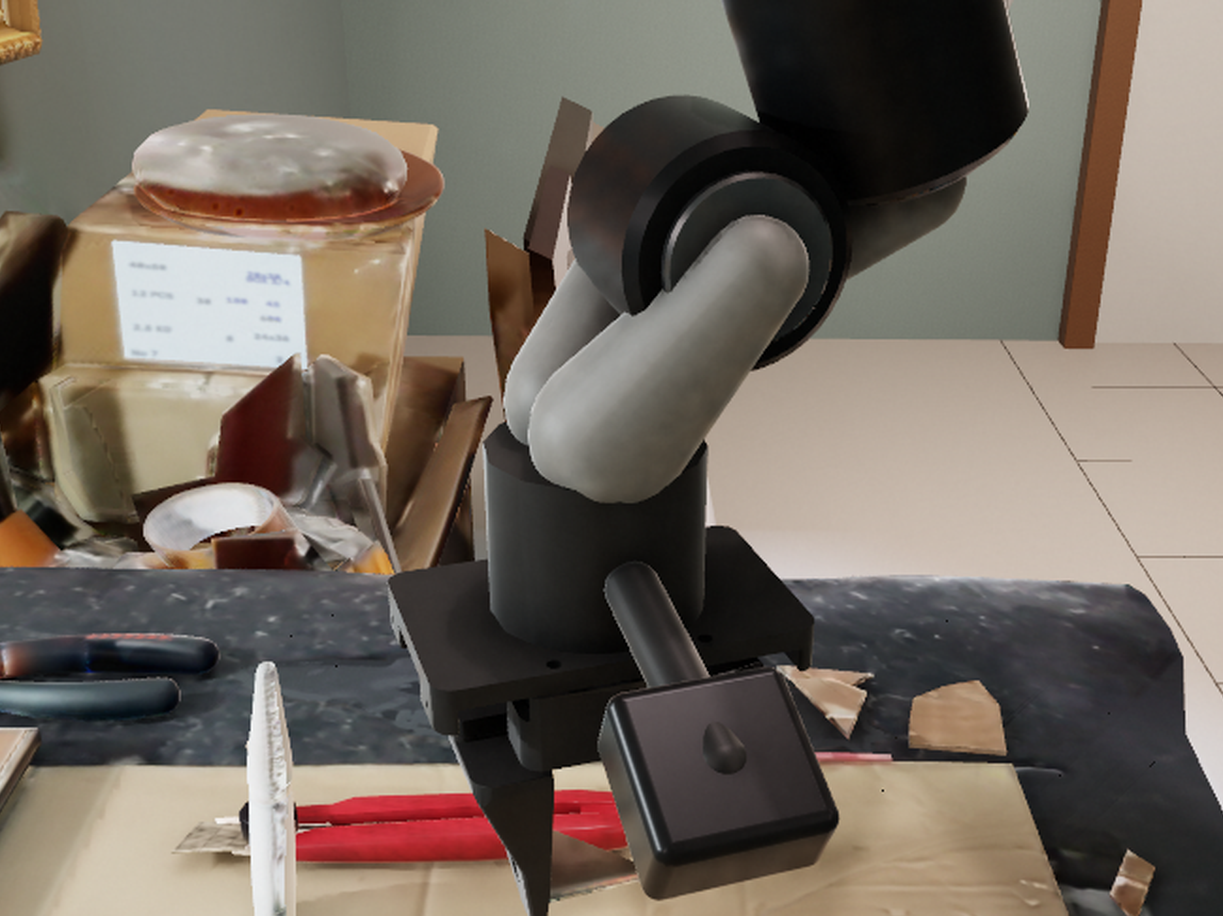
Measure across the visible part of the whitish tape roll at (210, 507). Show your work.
True size ≈ 7.8 cm
Opposite edges: (154, 551), (271, 493)
Size in the image = √((271 − 154)² + (551 − 493)²) = 131 px
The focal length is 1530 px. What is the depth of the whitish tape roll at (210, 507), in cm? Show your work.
Distance from the camera = focal length × true size ÷ size in the image = 1530 × 7.8 ÷ 131 = 91.1 cm
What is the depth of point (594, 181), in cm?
36.6
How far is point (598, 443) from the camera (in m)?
0.355
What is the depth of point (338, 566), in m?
0.913
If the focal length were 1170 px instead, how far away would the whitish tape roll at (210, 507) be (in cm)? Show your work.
Distance from the camera = focal length × true size ÷ size in the image = 1170 × 7.8 ÷ 131 = 69.7 cm
